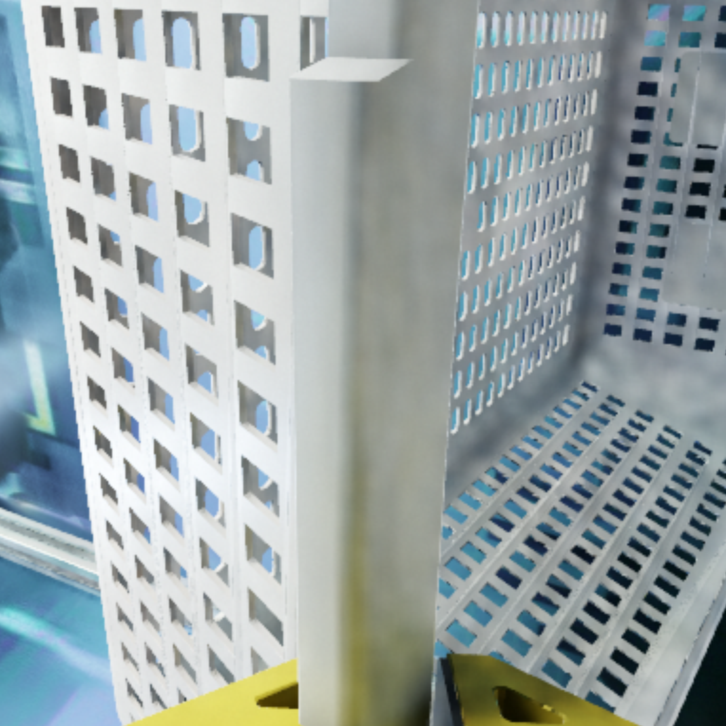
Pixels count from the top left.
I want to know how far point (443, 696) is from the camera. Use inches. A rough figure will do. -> Around 3 inches.
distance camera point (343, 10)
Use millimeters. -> It's about 47 millimeters away.
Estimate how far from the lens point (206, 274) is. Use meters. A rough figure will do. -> It's roughly 0.09 meters from the lens.
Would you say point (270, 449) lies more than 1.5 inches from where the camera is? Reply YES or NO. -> YES
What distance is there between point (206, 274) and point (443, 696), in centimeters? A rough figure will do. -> Best guess: 5 centimeters.
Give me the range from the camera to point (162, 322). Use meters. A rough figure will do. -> Somewhere near 0.11 meters.
